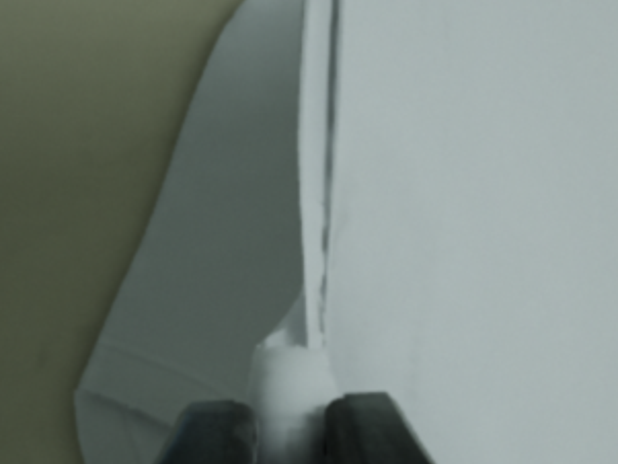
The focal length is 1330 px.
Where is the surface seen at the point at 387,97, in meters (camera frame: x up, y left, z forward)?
(0.016, -0.009, 0.161)

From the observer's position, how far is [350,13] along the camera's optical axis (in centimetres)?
15.7

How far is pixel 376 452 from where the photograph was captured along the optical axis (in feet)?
0.356

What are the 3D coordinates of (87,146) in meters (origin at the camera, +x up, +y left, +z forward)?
(0.034, 0.089, 0.541)

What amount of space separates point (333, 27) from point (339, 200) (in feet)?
0.073

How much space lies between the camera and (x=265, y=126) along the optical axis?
0.508 m

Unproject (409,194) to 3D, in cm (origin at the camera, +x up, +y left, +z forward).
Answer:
(0.5, -1.2, 16.2)

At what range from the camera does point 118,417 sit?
0.490 metres

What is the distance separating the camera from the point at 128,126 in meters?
0.537

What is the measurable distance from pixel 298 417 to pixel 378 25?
5.8 centimetres

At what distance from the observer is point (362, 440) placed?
0.111 meters

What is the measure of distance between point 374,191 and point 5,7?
17.86 inches

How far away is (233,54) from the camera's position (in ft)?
1.704

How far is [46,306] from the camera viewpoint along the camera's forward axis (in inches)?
20.60

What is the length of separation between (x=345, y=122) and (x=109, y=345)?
0.360 metres

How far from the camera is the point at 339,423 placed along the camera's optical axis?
11.5 centimetres
